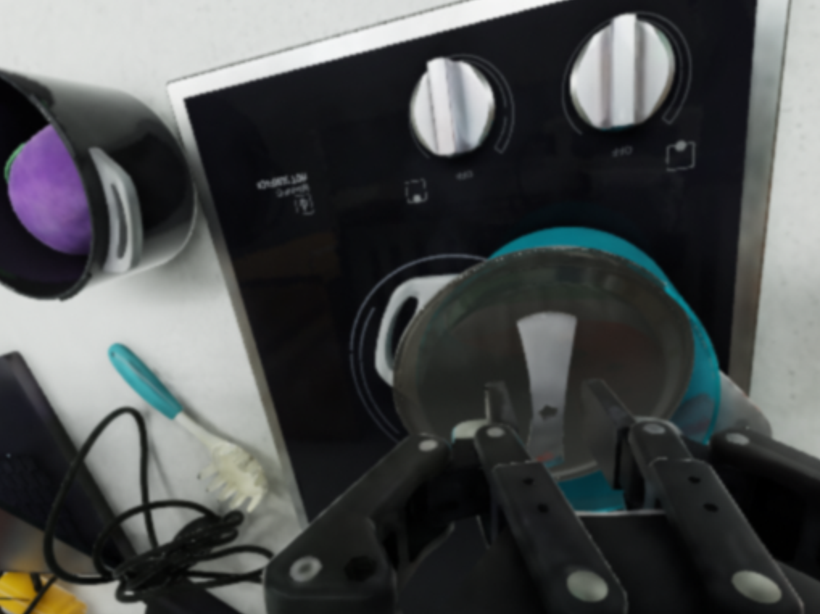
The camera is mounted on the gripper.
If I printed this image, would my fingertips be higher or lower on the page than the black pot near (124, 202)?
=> lower
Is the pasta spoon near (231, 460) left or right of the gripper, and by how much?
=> 8.1 inches left
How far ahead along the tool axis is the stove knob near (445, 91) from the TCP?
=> 2.9 inches
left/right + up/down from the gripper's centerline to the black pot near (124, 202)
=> 7.4 inches left; 2.7 inches up
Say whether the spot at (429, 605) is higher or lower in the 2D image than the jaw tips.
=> lower
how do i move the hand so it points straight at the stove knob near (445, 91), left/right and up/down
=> 1.5 inches left; 4.5 inches up
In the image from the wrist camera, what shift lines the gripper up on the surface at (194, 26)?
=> 6.9 inches left; 6.2 inches up
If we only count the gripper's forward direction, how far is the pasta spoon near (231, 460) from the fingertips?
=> 6.4 inches
